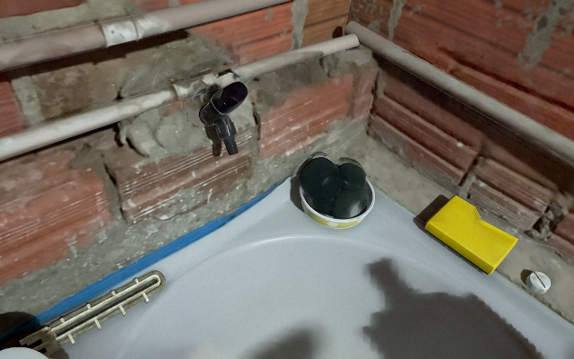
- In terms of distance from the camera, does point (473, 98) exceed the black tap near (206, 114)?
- yes
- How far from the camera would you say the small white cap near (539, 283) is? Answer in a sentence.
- The camera is 557 mm from the small white cap near (539, 283).
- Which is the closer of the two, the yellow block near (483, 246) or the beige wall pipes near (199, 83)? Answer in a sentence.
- That would be the beige wall pipes.
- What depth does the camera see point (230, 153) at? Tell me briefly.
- Maybe 473 mm.
